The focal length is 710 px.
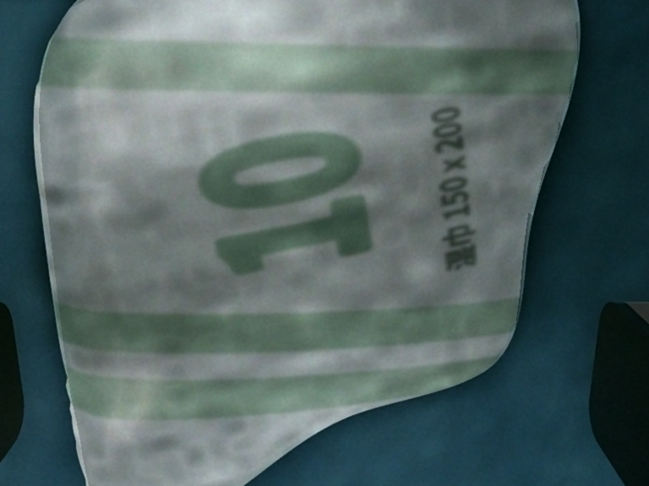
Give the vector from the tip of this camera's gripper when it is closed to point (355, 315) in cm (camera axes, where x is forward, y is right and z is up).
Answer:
(0.9, 0.8, 0.3)

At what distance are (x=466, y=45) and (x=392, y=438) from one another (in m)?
0.076

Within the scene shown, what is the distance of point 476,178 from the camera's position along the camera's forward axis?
117 mm

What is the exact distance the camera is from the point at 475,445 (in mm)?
142

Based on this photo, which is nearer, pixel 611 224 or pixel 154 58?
pixel 154 58

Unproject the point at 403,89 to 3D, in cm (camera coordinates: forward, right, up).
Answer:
(11.0, 1.2, 2.4)

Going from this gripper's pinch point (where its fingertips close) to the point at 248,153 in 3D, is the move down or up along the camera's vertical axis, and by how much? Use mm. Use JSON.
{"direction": "up", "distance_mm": 30}

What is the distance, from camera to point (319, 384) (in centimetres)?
12.3

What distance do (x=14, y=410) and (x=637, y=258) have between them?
0.357 feet

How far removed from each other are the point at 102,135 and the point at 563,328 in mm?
90

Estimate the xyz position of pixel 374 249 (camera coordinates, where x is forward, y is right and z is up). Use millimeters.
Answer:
(117, 8, -1)

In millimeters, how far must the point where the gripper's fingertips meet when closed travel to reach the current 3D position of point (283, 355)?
11

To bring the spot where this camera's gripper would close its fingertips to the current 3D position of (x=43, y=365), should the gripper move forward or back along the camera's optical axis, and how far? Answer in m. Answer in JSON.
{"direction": "forward", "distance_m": 0.023}

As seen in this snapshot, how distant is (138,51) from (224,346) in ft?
0.160

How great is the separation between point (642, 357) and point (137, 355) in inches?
3.03

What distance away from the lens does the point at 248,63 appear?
105 mm

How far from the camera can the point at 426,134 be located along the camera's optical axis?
11.3cm

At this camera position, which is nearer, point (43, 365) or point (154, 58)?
point (154, 58)

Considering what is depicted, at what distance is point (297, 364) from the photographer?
12.1cm

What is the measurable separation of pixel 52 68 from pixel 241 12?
0.096 ft

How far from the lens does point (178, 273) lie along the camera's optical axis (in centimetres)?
11.4

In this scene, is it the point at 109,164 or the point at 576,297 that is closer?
the point at 109,164

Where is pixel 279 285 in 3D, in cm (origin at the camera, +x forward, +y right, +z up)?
(11.7, -0.7, -0.7)

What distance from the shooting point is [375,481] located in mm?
144

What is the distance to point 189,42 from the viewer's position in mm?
103
